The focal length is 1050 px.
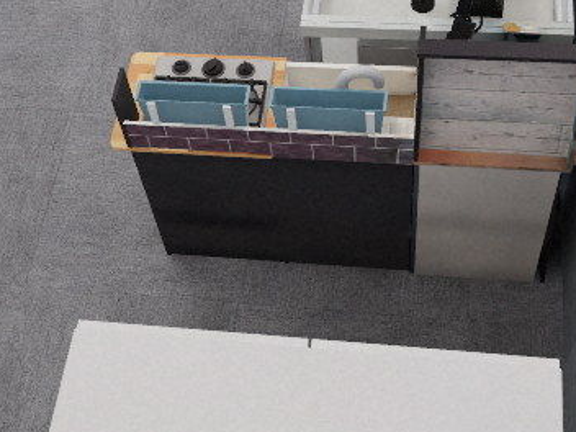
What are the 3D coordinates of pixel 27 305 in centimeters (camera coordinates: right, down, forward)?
(-71.2, 24.3, 285.0)

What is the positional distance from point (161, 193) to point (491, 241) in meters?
0.830

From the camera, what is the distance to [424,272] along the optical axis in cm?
279.8

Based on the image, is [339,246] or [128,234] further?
[128,234]

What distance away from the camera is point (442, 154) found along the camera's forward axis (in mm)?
2365

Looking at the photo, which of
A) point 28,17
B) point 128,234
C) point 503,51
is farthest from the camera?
point 28,17

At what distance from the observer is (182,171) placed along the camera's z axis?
2.517 meters

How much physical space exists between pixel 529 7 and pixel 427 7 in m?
0.251

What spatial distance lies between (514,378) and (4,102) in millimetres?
1970

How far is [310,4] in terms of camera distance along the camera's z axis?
2654 millimetres

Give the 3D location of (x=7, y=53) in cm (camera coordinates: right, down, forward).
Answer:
(-90.3, -52.3, 333.5)

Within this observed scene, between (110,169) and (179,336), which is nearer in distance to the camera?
(179,336)

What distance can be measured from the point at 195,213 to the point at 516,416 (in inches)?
43.67

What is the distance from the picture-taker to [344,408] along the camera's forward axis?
1.873 m

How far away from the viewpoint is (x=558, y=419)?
183.4 centimetres

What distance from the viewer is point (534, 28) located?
8.344 feet

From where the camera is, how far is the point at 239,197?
2589 mm

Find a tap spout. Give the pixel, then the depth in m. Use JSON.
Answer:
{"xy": [364, 71], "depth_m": 2.224}
